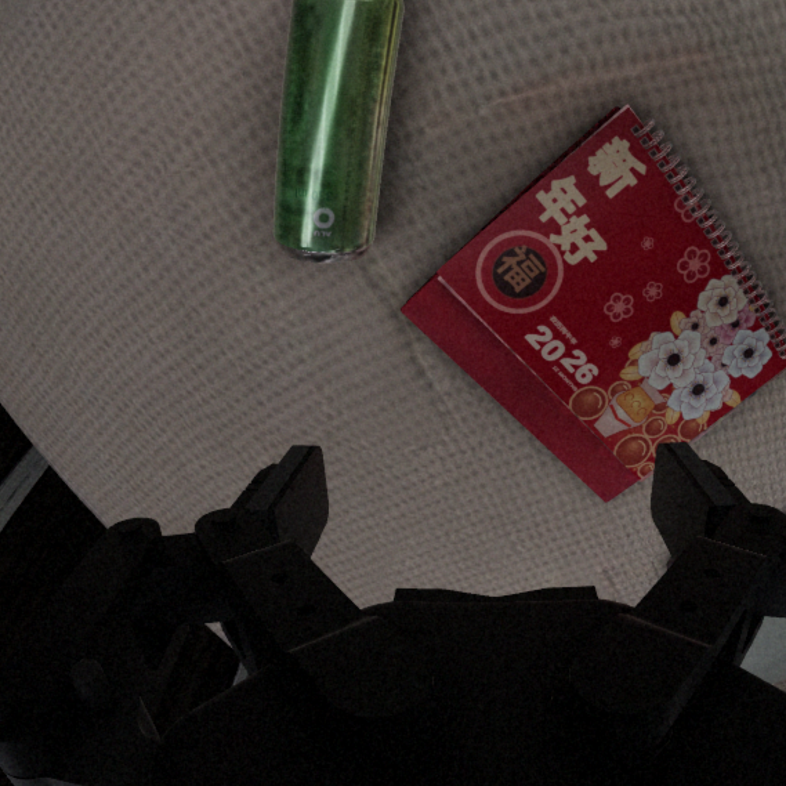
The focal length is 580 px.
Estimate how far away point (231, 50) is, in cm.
26.8
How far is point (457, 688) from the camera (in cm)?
6.4
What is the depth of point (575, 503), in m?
0.43
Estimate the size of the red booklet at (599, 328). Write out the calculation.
Actual size ≈ 17.9 cm
Opposite edges: (508, 412), (720, 219)
Size in pixels = √((720 − 508)² + (412 − 219)²) = 287 px
